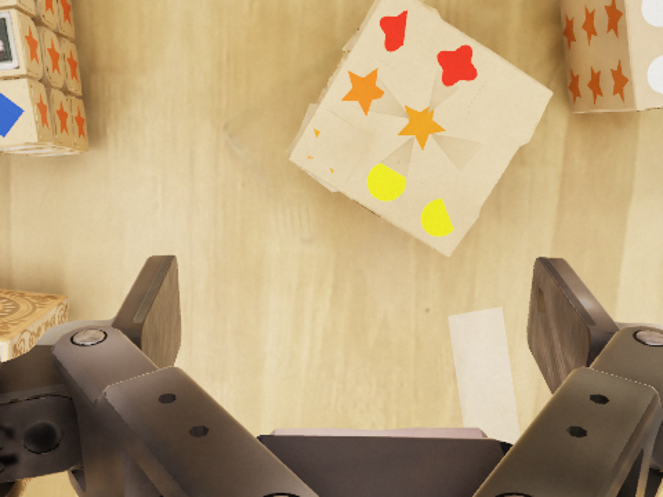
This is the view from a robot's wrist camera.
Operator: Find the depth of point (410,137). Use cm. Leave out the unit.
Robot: 21.9
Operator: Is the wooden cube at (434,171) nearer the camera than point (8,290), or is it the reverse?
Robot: wooden cube at (434,171)
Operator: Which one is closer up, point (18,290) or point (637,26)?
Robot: point (637,26)
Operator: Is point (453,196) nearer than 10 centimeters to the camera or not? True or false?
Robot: false
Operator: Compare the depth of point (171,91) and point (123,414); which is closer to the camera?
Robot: point (123,414)
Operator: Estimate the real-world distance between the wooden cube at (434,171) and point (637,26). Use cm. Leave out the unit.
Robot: 6.9
